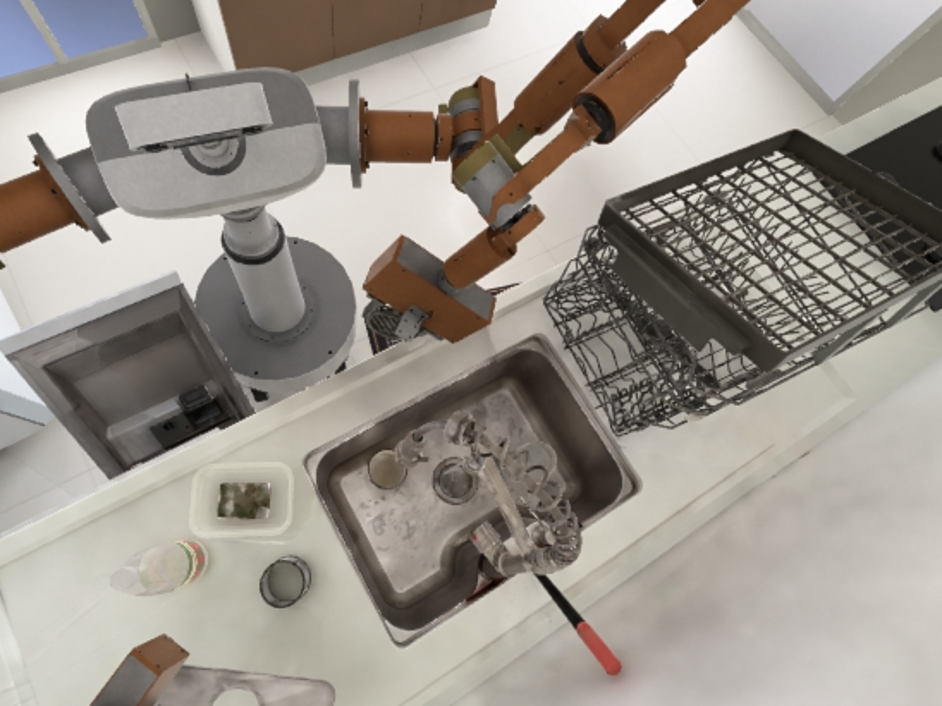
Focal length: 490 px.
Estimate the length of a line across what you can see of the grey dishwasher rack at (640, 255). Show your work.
True span ≈ 40.0 cm
Opposite edges: (747, 146), (828, 359)
Apparent span = √((828 - 747)² + (359 - 146)²) = 228 px
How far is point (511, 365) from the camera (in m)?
1.230
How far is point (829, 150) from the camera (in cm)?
84.2
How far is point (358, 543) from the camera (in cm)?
114.4
